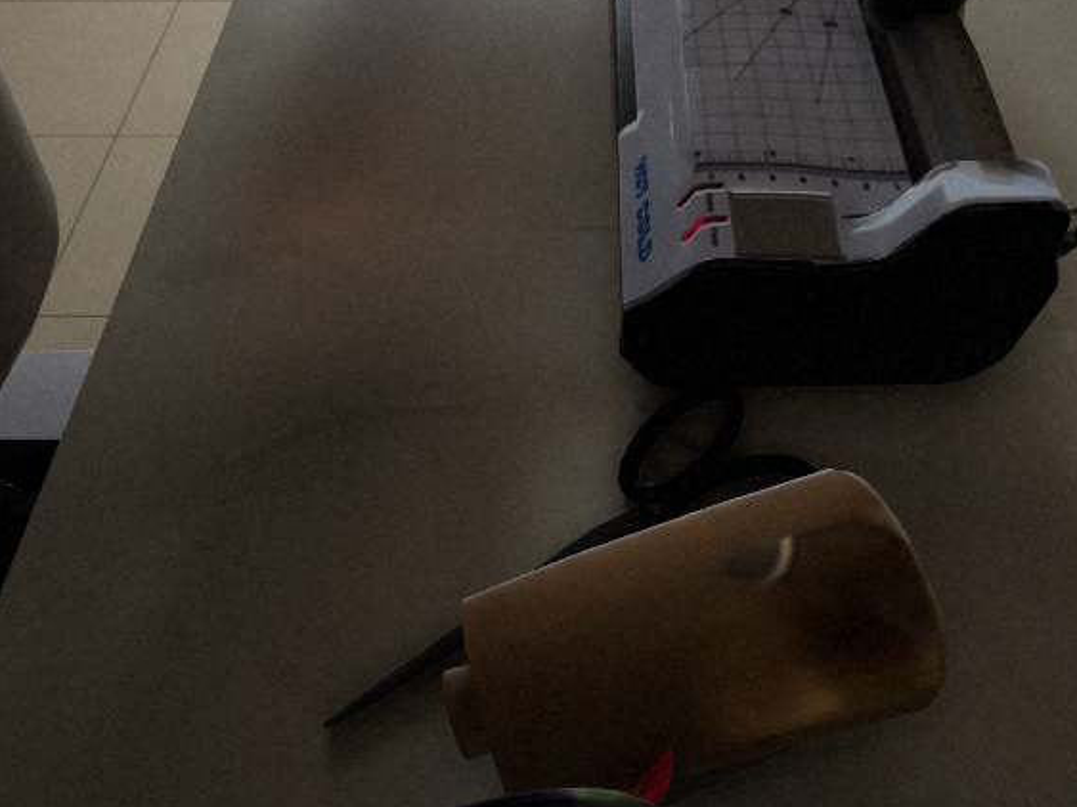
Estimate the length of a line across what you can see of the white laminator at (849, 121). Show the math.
True span ~ 13.7 cm
Endpoints: (612, 128), (1002, 118)
Span in pixels = sqrt((1002 - 612)**2 + (128 - 118)**2) = 390 px
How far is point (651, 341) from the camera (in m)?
0.272
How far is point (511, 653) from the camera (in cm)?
18.8
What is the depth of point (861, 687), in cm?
19.0
